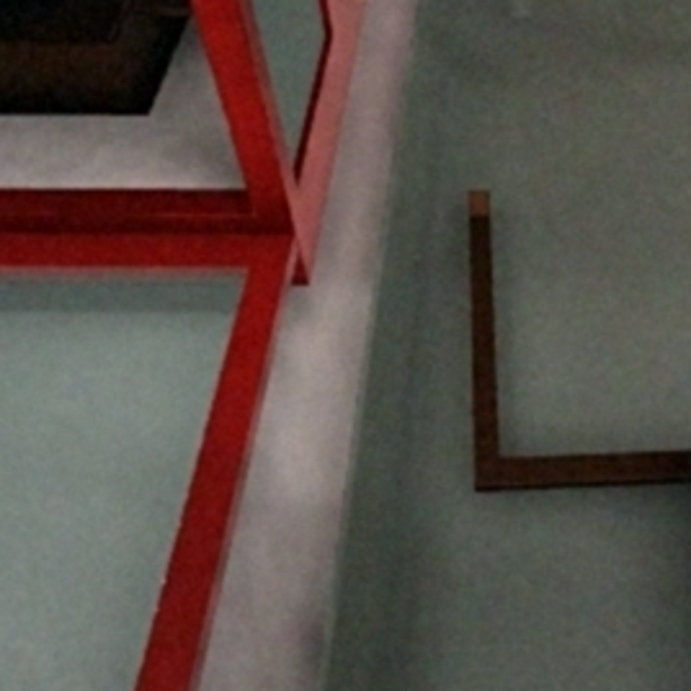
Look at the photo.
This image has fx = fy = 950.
**Question:** Which is nearer to us in this shot, pixel (527,269) or pixel (364,514)?
A) pixel (527,269) B) pixel (364,514)
**Answer:** B

**Question:** Is it pixel (560,148) or pixel (264,674) that's farther from the camera?
A) pixel (560,148) B) pixel (264,674)
**Answer:** A

**Question:** Is pixel (344,63) nearer than 500 millimeters to the camera or not?
A) Yes B) No
**Answer:** A

**Question:** How far apart are pixel (364,514) and pixel (560,148) in real space, point to point?
A) 118 millimeters B) 62 millimeters
**Answer:** A

**Question:** Can you measure pixel (679,400) to pixel (344,63)?
A) 131 millimeters B) 243 millimeters C) 39 millimeters D) 71 millimeters
**Answer:** A

**Question:** is pixel (681,496) closer than 120 millimeters to the camera
A) No B) Yes
**Answer:** A

